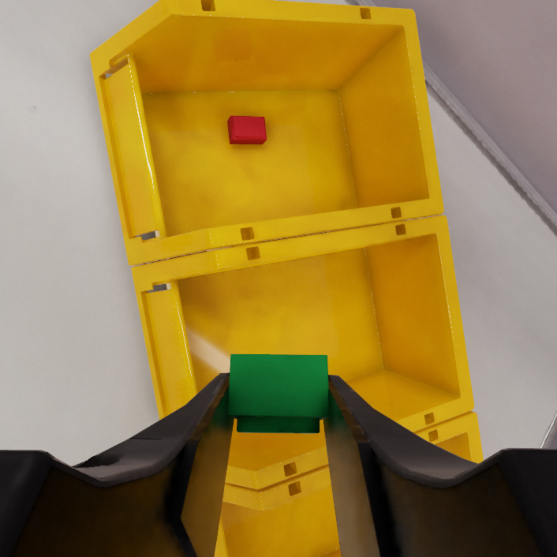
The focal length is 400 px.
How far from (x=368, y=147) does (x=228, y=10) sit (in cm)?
12.9

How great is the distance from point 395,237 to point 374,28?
120 millimetres

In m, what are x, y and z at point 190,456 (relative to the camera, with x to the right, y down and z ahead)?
(-0.018, 0.037, 0.083)

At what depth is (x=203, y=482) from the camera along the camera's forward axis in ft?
0.307

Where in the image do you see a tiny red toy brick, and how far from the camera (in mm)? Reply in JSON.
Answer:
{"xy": [257, 128], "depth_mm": 267}

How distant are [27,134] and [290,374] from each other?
21.8 centimetres

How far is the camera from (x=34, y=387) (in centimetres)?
23.5

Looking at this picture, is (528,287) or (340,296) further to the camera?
(528,287)

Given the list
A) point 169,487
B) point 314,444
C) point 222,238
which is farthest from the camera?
point 314,444

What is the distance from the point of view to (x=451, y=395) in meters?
0.246

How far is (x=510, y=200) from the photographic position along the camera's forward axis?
0.363 m

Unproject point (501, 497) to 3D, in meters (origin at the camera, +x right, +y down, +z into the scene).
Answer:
(0.020, 0.020, 0.036)

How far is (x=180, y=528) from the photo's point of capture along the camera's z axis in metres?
0.078

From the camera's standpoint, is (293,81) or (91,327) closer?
(91,327)

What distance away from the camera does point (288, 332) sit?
0.937ft

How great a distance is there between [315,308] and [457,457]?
0.720 ft

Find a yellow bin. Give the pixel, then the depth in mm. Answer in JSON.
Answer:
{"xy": [339, 114], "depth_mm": 302}

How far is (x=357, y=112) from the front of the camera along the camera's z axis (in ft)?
0.937

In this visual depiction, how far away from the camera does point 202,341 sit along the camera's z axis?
26.5 cm
